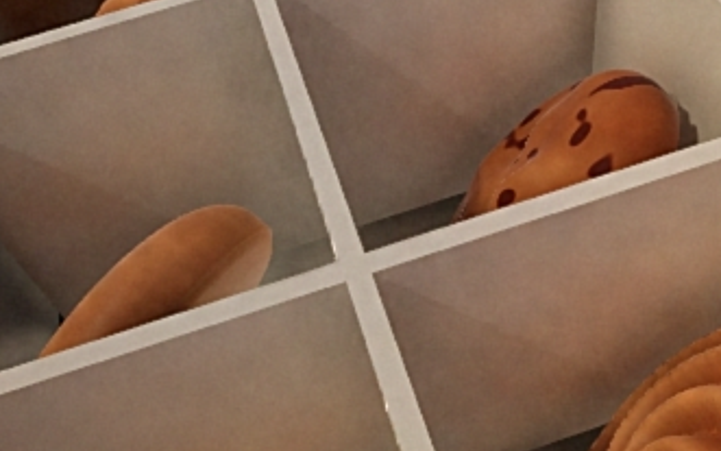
> For this image, determine the depth of point column 469, row 83. (in inches)
About 4.8 inches.
> Looking at this photo, what's the depth of point column 493, row 40, in inches?
About 4.6 inches.
> Work out how far point column 321, row 88 is from point column 3, row 421. (in inches)
About 2.3 inches.
> Give me the depth of point column 332, row 114. (in inches)
About 4.7 inches.
> What's the camera's distance to point column 702, row 179, in inches?
About 3.0 inches.
> Work out how far point column 460, row 386 is from the camera's viewpoint. (in inches)
About 3.6 inches.
> Can you tell how far point column 321, row 88 is from the camera, in inches?
About 4.5 inches.
